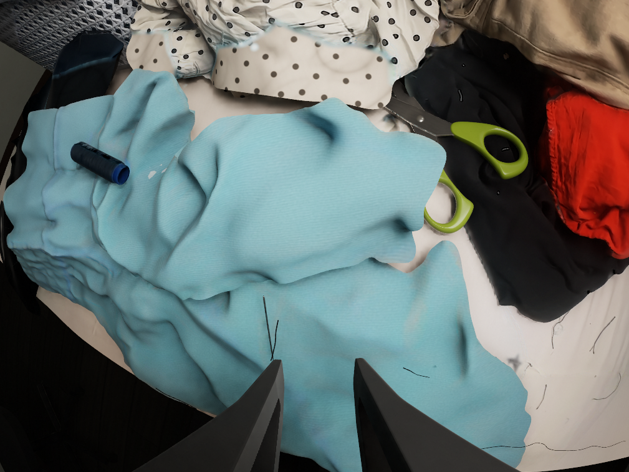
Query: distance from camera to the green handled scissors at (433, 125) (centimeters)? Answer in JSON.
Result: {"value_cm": 20.9}
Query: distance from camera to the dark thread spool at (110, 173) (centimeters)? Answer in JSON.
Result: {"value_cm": 17.2}
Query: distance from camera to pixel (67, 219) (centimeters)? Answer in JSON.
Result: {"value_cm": 19.2}
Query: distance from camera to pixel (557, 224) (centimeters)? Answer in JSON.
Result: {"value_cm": 16.9}
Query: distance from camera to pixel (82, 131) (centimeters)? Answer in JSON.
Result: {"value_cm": 19.0}
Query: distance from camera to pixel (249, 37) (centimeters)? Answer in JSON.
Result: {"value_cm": 17.7}
